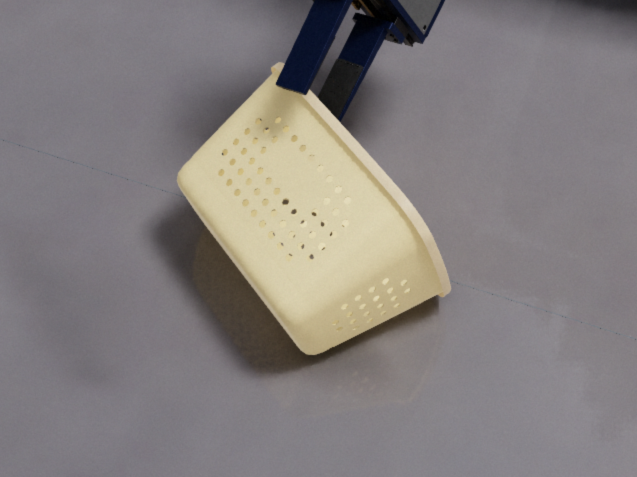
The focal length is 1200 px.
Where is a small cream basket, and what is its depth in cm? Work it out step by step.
Pixel: (237, 201)
Endpoints: (232, 115), (388, 319)
Span in the image = √((388 − 232)² + (319 − 115)²) = 257 px
Real span ≈ 20.2 cm
Depth = focal length × real span / span in the image = 1200 × 20.2 / 257 = 94.3 cm
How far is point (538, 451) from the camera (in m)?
0.891
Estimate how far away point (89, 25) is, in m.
1.159
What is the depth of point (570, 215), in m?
1.033
